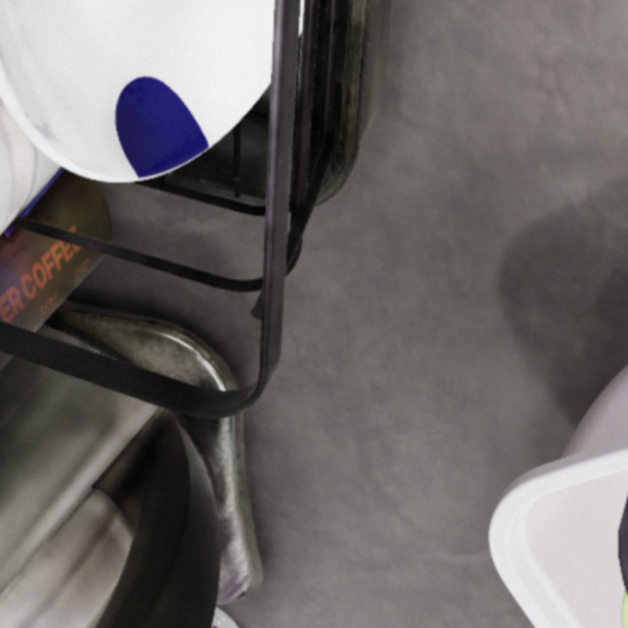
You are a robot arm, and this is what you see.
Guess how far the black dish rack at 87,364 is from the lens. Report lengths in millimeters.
~313 mm
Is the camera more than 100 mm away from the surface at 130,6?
Yep
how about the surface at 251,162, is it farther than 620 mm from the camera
Nope
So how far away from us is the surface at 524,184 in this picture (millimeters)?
~367 mm
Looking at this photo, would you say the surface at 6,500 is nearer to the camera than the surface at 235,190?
Nope
